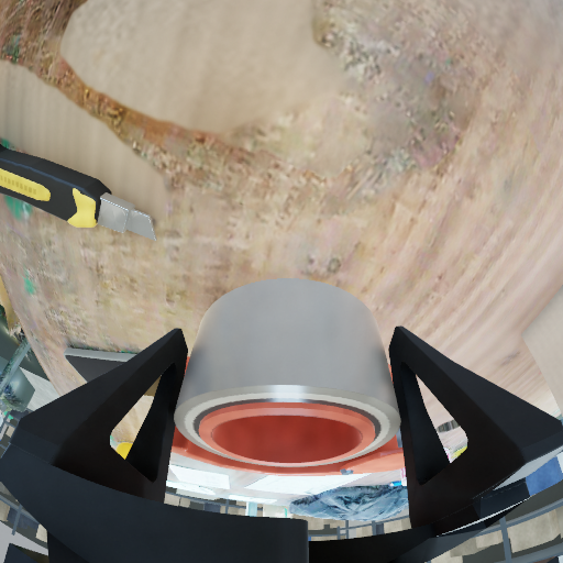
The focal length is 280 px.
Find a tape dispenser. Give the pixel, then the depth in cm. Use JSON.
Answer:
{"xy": [265, 343], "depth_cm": 8.7}

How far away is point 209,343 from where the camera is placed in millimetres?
99

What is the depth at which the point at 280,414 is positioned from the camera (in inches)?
3.26

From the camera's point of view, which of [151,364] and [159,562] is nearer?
[159,562]

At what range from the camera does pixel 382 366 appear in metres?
0.10

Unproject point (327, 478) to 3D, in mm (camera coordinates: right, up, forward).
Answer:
(102, -439, 523)

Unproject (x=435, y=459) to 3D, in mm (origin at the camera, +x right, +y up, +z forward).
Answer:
(56, -64, 78)

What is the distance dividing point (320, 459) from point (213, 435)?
0.05m

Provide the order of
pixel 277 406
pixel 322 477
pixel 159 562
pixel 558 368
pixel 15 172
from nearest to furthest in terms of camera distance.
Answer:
pixel 159 562 → pixel 277 406 → pixel 15 172 → pixel 558 368 → pixel 322 477

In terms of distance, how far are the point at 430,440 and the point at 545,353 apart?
218 millimetres

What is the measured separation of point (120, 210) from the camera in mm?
144

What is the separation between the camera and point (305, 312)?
9.8 centimetres

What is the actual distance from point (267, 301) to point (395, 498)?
2.867 feet

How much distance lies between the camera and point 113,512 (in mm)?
32

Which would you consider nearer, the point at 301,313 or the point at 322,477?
the point at 301,313

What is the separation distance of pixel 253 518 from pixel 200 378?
0.188 feet

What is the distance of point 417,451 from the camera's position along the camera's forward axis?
0.08 meters

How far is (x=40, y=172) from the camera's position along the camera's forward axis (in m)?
0.12
